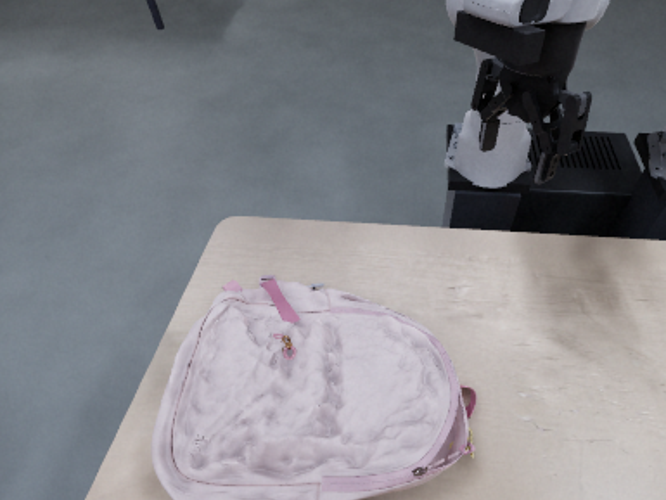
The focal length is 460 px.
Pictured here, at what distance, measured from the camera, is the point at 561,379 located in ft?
2.166

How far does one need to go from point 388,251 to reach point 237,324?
12.68 inches

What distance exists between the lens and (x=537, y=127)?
47.7cm

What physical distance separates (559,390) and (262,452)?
0.446 metres

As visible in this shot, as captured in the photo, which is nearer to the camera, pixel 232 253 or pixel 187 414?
pixel 187 414

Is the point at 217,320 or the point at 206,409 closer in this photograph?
the point at 206,409

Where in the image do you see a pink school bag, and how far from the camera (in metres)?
[313,416], 0.606 metres

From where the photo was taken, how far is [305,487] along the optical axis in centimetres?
55.5

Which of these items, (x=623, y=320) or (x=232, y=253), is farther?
(x=232, y=253)

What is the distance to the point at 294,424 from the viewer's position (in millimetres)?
594

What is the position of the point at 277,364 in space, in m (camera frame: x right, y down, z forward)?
(-0.077, 0.169, 0.664)

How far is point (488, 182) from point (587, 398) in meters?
0.473

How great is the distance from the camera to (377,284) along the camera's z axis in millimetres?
816

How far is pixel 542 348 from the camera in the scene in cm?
69.9

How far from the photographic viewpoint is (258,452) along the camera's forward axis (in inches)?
22.94

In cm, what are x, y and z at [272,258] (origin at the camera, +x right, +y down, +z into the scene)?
(-10.9, 2.2, 87.7)

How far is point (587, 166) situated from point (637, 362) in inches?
24.54

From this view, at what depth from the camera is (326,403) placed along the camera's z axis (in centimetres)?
61.2
